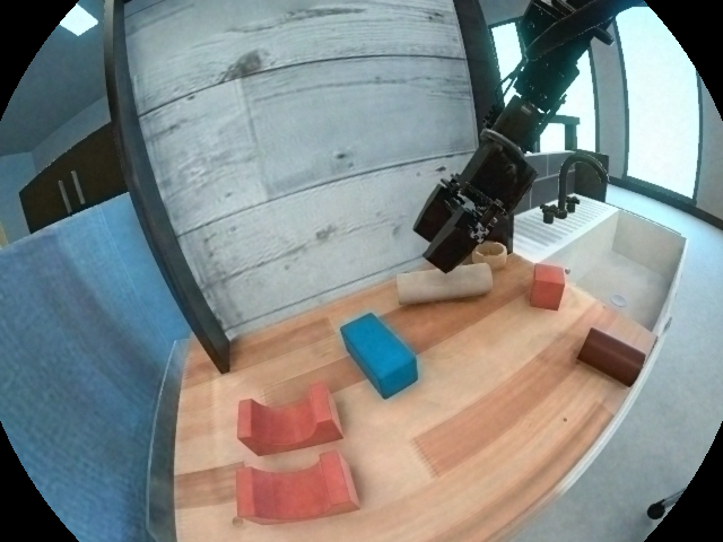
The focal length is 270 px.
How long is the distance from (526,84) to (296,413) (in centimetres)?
28.6

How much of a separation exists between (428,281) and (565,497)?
671 millimetres

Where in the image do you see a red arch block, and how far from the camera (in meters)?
(294,427), 0.148 meters

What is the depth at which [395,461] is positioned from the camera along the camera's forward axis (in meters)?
0.13

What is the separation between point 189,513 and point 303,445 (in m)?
0.10

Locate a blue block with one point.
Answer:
[363,340]

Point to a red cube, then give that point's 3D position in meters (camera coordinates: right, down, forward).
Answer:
(547, 281), at (0.157, 0.009, 0.190)

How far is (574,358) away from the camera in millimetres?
152

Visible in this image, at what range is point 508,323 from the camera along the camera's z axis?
0.665 feet

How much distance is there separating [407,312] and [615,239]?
0.51 m

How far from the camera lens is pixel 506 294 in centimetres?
23.5

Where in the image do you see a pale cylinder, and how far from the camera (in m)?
[408, 290], 0.236 m

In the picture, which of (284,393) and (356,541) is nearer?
(356,541)

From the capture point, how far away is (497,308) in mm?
221

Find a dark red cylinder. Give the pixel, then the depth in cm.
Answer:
[602,344], 12.6 cm

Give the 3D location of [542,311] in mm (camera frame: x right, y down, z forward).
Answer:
(163, 36, 203)

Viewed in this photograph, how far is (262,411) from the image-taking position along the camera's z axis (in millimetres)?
151

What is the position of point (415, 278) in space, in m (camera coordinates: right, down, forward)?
(0.048, 0.007, 0.238)

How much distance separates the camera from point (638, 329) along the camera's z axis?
0.14 m

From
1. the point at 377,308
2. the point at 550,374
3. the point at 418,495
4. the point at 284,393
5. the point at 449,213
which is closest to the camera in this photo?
the point at 418,495

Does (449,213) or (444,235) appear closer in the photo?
(444,235)

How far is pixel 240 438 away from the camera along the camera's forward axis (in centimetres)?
12.6
